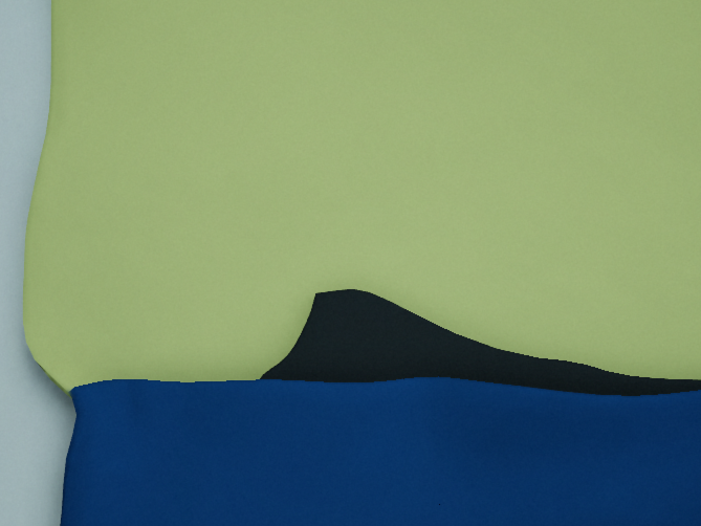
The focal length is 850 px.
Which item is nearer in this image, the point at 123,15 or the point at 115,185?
the point at 115,185

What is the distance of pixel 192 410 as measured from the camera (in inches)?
7.91

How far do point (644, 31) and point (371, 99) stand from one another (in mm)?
97

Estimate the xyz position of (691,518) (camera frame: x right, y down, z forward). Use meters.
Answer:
(0.080, 0.060, 0.198)

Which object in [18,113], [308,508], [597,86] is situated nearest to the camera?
[308,508]

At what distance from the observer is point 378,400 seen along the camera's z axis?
0.671 ft

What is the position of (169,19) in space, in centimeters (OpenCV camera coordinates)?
(-5.4, -7.3, 25.9)

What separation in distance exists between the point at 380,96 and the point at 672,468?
13.1cm

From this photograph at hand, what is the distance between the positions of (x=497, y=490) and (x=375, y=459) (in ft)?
0.10

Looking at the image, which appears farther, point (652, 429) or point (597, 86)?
point (597, 86)

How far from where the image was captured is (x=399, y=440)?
20.2 cm

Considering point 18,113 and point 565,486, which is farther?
point 18,113

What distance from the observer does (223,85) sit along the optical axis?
25.0cm

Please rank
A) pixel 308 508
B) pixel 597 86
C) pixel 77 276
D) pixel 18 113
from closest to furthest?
pixel 308 508 < pixel 77 276 < pixel 18 113 < pixel 597 86

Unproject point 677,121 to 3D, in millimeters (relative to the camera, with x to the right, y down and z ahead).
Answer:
(101, -44, 261)

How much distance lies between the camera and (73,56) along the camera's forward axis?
250mm

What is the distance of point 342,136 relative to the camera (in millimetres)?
246

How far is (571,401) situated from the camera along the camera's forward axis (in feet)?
0.66

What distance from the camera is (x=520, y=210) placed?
241mm

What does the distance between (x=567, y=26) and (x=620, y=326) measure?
0.341ft

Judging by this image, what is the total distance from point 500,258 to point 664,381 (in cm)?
5.4

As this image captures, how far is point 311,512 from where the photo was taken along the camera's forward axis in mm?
193
